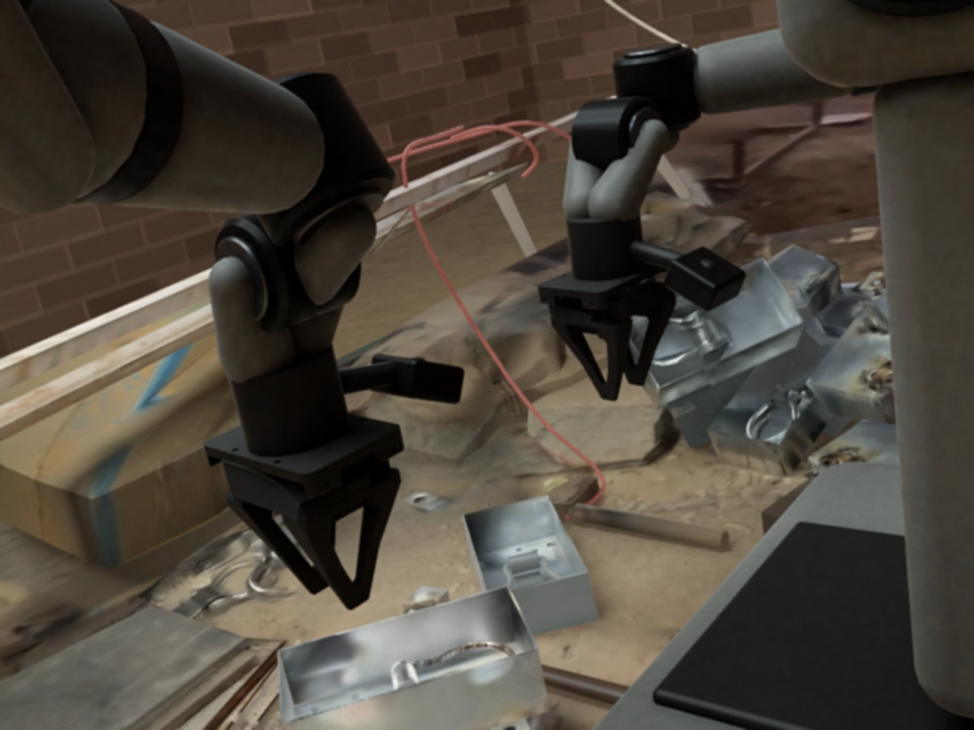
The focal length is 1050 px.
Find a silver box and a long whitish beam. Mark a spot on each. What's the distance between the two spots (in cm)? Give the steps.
Silver box: at (522, 562), depth ≈ 105.3 cm
Long whitish beam: at (146, 355), depth ≈ 100.4 cm
Gap in the image plane ≈ 41.8 cm
Depth gap = 105.3 − 100.4 = 4.9 cm
Total distance = √(gap in the image plane² + depth gap²) = √(41.8² + 4.9²) = 42.1 cm
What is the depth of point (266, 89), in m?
0.391
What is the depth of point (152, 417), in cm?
113.8
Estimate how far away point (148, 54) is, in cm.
30.8
